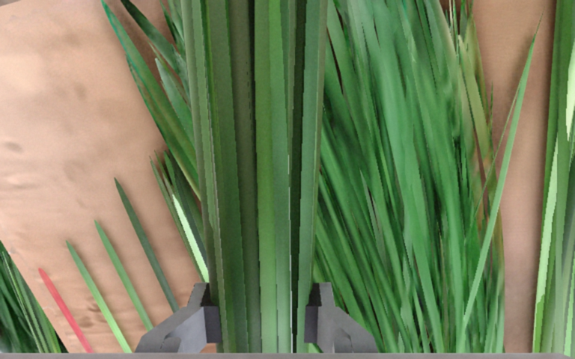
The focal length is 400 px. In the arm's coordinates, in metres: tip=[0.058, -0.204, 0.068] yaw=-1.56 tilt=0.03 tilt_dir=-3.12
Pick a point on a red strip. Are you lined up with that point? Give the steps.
Red strip: at (73, 324)
Spot straight below the gripper: (270, 216)
Error right in the picture ~ -0.147 m
Error up in the picture ~ -0.101 m
Picture right, in the arm's axes = (cos(yaw), sin(yaw)) = (cos(-1.56), sin(-1.56)) = (0.011, -1.000)
Picture up, in the arm's axes = (-sin(yaw), cos(yaw)) = (1.000, 0.011)
Move = error right * picture right + error up * picture up = -0.147 * (0.011, -1.000) + (-0.101) * (1.000, 0.011) = (-0.103, 0.146) m
New position = tip + move = (0.058, -0.204) + (-0.103, 0.146) = (-0.045, -0.058) m
Distance to move = sqrt((-0.103)**2 + 0.146**2) = 0.179 m
Lined up (within 0.02 m)? 0.179 >= 0.02, so no
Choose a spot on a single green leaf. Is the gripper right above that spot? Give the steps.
Single green leaf: at (114, 324)
Spot straight below the gripper: (270, 216)
Error right in the picture ~ -0.118 m
Error up in the picture ~ -0.103 m
Picture right, in the arm's axes = (cos(yaw), sin(yaw)) = (cos(-1.56), sin(-1.56)) = (0.011, -1.000)
Picture up, in the arm's axes = (-sin(yaw), cos(yaw)) = (1.000, 0.011)
Move = error right * picture right + error up * picture up = -0.118 * (0.011, -1.000) + (-0.103) * (1.000, 0.011) = (-0.104, 0.117) m
New position = tip + move = (0.058, -0.204) + (-0.104, 0.117) = (-0.046, -0.087) m
Distance to move = sqrt((-0.104)**2 + 0.117**2) = 0.157 m
Lined up (within 0.02 m)? 0.157 >= 0.02, so no
